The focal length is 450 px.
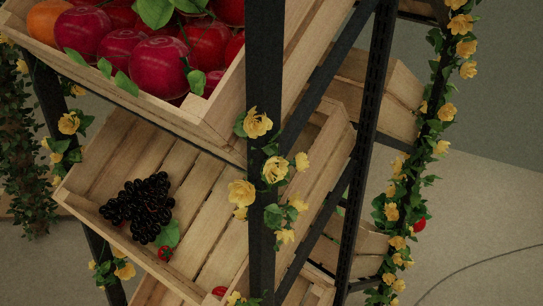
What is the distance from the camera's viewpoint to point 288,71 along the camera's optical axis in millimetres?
543

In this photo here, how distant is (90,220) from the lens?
2.703ft

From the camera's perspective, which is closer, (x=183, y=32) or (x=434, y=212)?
(x=183, y=32)

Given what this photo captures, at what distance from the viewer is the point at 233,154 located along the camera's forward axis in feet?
1.693

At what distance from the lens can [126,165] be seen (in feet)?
3.207

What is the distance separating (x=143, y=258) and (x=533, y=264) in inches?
68.03

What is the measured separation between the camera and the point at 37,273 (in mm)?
1780

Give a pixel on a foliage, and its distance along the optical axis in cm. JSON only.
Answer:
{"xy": [151, 11], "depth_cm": 56.8}

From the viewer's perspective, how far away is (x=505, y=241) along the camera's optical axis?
196.4 centimetres

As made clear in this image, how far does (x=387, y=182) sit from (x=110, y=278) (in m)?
1.550

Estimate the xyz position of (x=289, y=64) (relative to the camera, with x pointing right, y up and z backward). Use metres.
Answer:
(0.022, 0.106, -0.539)

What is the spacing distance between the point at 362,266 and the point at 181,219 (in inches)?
22.48

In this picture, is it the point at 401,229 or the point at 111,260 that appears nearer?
the point at 111,260

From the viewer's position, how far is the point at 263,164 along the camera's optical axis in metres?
0.505

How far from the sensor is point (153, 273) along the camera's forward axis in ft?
2.350

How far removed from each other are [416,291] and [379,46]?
4.367 ft

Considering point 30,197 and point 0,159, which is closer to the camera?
point 0,159

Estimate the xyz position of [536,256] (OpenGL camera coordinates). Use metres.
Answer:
(1.124, -0.437, -1.899)
